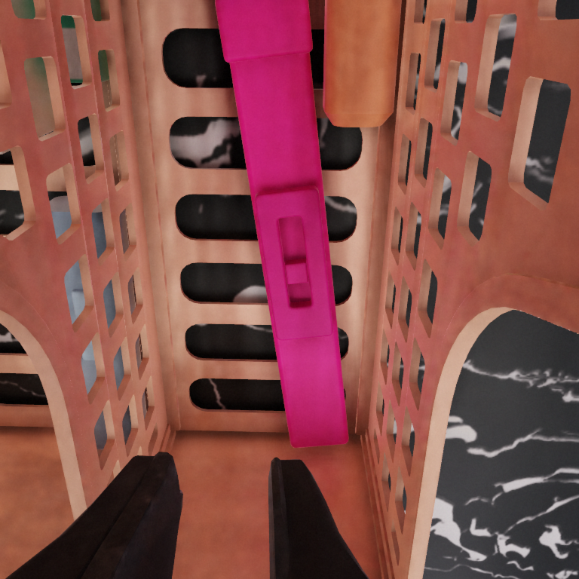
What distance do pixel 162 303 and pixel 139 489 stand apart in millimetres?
118

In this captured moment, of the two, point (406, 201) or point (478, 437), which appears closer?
point (406, 201)

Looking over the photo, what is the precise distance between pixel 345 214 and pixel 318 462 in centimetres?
9.5

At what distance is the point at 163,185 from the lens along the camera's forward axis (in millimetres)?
180

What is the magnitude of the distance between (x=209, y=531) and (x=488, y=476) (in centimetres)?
12.3

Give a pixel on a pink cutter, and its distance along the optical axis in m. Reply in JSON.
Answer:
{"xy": [270, 87], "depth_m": 0.154}

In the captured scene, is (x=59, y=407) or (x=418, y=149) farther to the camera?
(x=418, y=149)

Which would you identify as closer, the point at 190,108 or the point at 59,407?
the point at 59,407

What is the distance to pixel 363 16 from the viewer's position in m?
0.14

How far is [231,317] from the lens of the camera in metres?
0.20

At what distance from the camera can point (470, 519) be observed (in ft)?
0.82

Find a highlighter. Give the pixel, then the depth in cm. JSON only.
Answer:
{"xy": [356, 32], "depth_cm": 14.1}

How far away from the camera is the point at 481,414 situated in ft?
0.73

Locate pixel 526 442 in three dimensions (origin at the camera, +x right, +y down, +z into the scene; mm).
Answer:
(97, 63, 230)

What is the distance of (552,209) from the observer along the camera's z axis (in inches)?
2.54

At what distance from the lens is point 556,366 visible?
0.21 m

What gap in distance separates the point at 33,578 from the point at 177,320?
0.458 feet

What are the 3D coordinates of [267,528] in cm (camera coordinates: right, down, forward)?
(-0.7, 7.9, 18.5)

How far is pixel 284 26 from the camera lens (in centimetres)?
14.5
